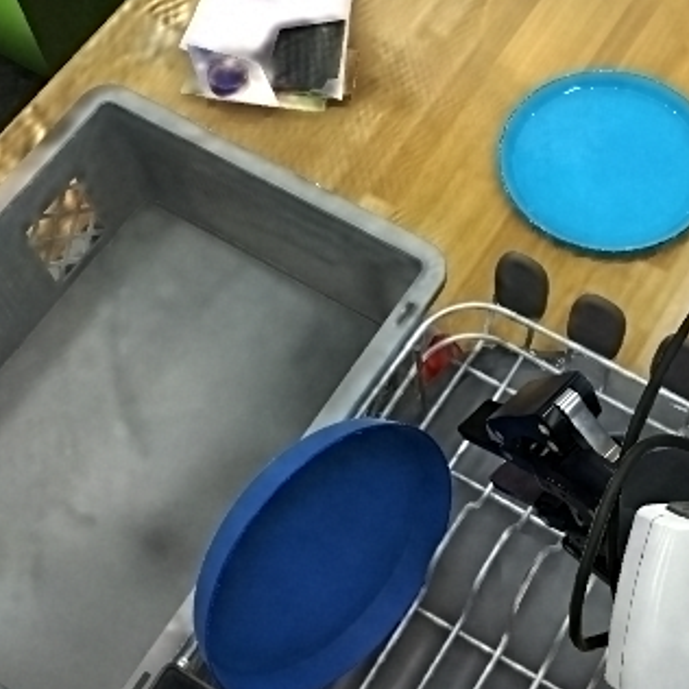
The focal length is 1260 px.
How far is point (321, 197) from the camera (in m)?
0.863
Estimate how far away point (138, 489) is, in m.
0.893
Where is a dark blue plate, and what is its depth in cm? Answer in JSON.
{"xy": [264, 615], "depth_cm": 72.7}
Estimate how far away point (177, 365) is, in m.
0.937
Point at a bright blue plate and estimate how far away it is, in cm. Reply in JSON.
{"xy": [650, 151], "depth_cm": 102.4}
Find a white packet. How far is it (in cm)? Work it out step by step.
Position in the image: (295, 29)
Edge pixels: (194, 15), (348, 34)
Span in pixels = sqrt((348 - 194)**2 + (34 - 15)**2) = 155 px
Real span ~ 13.4 cm
Distance = focal length * real span / span in pixels = 1260 * 13.4 / 155 = 108.9 cm
